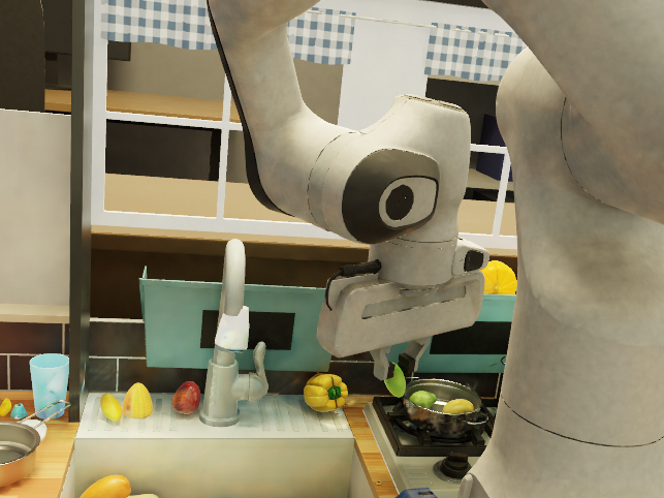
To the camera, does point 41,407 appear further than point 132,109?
No

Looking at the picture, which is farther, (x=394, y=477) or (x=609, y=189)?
(x=394, y=477)

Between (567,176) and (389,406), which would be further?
(389,406)

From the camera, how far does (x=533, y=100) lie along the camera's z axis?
48.2 cm

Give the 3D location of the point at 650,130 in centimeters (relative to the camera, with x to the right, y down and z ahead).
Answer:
(15.6, -5.8, 37.1)

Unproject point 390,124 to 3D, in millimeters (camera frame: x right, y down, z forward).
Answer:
(53, -112, 691)

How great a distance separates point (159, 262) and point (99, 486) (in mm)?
343

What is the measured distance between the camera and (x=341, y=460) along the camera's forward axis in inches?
36.68

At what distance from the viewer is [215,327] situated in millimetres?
941

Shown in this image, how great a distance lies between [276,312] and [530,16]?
24.03 inches

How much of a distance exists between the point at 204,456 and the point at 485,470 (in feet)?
1.553

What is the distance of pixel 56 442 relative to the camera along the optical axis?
0.850 m

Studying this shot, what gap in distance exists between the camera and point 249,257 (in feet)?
3.610

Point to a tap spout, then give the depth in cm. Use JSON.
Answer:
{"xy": [232, 311], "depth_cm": 79.1}

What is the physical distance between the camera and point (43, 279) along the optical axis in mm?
929

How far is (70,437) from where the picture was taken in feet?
2.832

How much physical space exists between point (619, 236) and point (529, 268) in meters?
0.063

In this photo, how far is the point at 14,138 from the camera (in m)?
0.882
